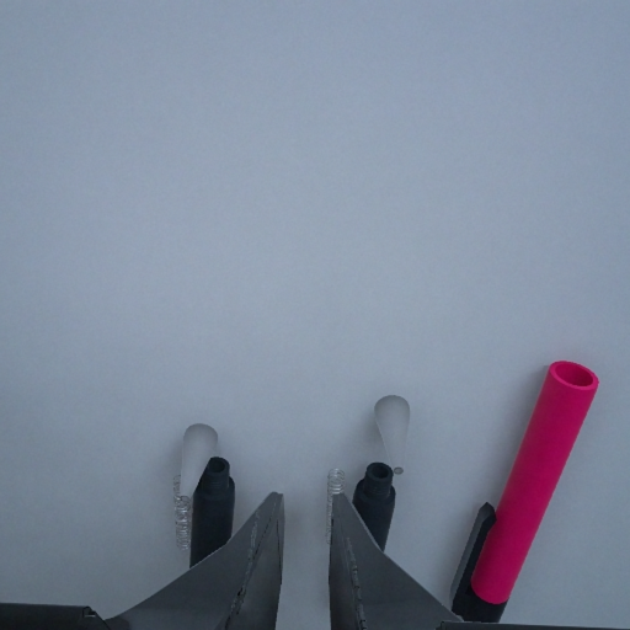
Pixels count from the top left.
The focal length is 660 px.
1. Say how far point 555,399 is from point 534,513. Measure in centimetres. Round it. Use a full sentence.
The direct distance between point 555,399 and point 534,513 works out to 3 centimetres.
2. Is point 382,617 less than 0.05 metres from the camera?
nope
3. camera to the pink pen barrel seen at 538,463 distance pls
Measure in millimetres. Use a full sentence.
The pink pen barrel seen at 538,463 is at a depth of 140 millimetres.
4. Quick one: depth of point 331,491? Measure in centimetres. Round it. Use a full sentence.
The camera is separated from point 331,491 by 15 centimetres.
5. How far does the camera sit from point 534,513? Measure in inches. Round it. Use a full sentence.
The z-distance from the camera to point 534,513 is 6 inches.
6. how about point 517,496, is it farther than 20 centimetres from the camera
nope
